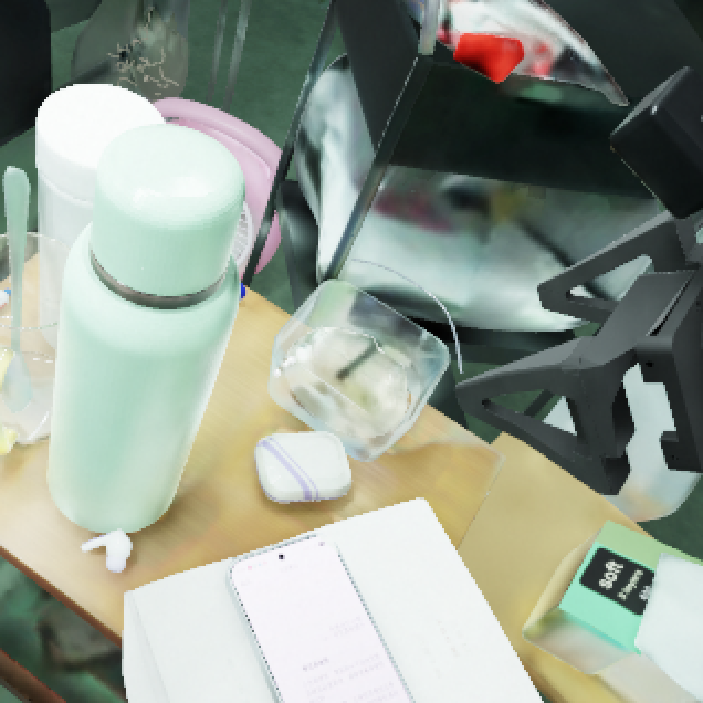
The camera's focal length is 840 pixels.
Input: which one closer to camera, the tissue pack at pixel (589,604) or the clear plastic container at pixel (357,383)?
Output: the clear plastic container
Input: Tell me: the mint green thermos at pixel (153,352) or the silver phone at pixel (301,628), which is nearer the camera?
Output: the mint green thermos
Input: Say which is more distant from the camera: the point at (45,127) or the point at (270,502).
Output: the point at (270,502)
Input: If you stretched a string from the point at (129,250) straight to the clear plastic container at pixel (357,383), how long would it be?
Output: roughly 280 mm
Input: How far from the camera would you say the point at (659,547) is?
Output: roughly 781 mm
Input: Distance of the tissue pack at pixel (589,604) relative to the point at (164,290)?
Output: roughly 517 mm
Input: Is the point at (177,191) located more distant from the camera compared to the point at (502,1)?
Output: no
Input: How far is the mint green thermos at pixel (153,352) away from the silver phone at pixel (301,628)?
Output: roughly 208 mm
